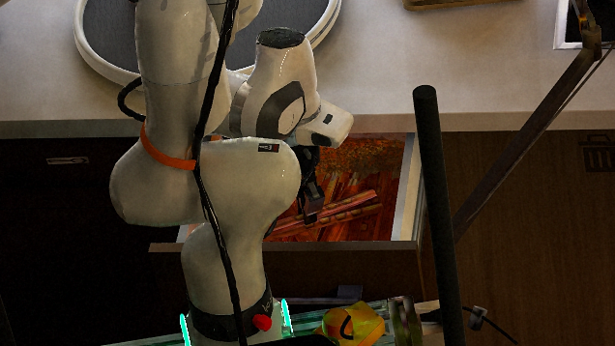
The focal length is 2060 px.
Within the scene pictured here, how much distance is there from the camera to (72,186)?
3.367 meters

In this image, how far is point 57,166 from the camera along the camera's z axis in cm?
338.9

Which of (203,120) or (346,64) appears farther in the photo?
(346,64)

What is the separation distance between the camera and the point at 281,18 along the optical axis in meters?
3.400

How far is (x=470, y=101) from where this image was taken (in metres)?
3.208

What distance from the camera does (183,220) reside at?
2.736 metres

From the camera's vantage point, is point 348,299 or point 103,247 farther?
point 103,247

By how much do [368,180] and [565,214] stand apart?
32.1 cm

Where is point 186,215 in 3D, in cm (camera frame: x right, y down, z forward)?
(-16.1, 5.6, 272.4)

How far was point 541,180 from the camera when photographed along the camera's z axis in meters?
3.270

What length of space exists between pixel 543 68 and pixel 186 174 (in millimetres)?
783

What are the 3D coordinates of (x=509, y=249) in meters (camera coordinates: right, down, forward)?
(0.331, 0.126, 3.379)

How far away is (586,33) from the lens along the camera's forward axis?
2.766 meters

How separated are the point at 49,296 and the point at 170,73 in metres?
1.094

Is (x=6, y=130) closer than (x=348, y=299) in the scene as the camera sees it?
No

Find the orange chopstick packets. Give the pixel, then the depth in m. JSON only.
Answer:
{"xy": [342, 204], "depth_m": 3.202}

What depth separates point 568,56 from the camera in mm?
3261

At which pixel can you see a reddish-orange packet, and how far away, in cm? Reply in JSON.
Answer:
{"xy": [353, 237], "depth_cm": 321.3}

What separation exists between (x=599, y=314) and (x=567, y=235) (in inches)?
7.38
